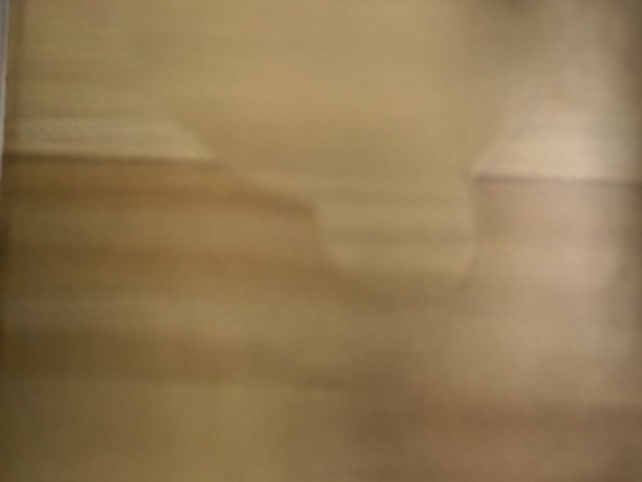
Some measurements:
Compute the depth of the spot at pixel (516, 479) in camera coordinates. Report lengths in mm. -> I'd estimate 378 millimeters.
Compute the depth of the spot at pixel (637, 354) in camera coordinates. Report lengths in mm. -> I'd estimate 374 millimeters.
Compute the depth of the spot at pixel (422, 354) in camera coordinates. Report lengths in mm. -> I'd estimate 379 millimeters.
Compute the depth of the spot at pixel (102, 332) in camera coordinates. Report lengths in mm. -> I'd estimate 385 millimeters.
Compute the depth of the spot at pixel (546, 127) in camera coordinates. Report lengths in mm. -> I'd estimate 374 millimeters.
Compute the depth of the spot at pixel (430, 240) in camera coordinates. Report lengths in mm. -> I'd estimate 378 millimeters.
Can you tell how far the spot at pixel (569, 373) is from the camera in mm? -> Roughly 376 millimeters.
